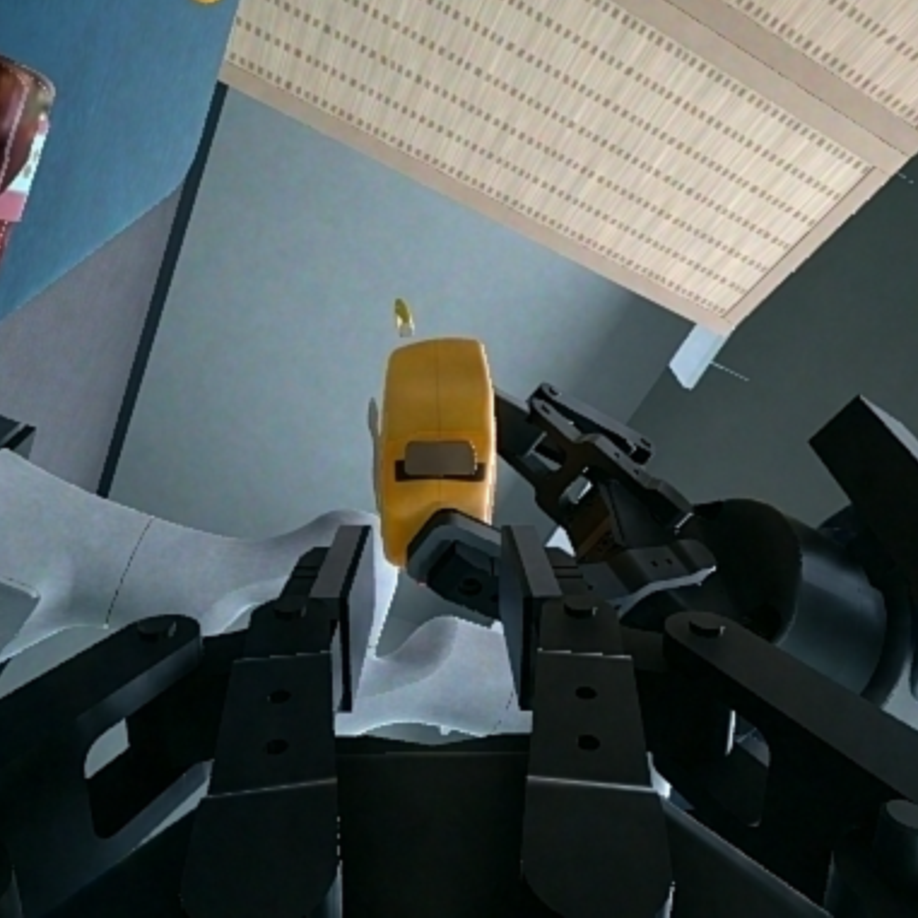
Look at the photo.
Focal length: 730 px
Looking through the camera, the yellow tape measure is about 0.185m away.
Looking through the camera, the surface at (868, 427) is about 0.260m away.
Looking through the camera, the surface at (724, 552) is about 0.260m away.
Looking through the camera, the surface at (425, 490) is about 0.184m away.
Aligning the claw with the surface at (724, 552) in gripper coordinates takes 0.101m to the right and 0.037m down.
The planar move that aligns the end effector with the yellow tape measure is 0.001m to the left and 0.029m up.
